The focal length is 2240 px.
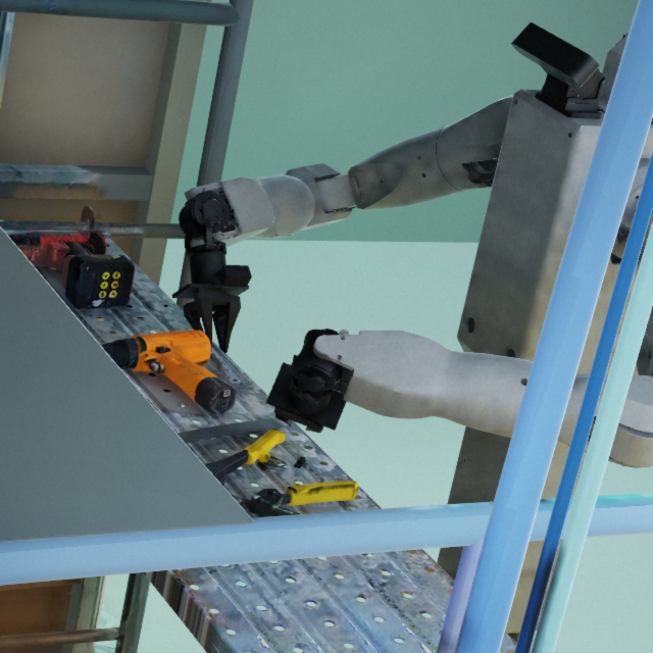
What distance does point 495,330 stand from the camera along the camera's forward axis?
11.511ft

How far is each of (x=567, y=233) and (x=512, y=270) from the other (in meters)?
0.12

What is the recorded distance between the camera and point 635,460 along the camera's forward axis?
9.775 feet

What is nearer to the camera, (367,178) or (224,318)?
(224,318)

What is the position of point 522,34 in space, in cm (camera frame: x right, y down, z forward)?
(29.8, -44.3, 339.8)

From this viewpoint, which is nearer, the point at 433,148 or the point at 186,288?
the point at 186,288

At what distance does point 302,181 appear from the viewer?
380.4cm

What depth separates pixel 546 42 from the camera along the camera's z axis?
3.35 m

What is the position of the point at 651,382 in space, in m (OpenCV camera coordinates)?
(0.433, 0.074, 2.987)

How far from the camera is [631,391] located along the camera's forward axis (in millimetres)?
2966

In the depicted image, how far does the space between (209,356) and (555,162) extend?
0.60 meters

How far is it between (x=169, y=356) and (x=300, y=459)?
0.29m

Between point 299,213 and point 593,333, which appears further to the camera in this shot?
point 299,213

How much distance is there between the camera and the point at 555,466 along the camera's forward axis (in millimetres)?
3576

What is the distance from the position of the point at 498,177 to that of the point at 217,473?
0.75m

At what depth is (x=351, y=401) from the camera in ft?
9.85

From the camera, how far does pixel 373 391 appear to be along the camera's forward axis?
295.2 centimetres
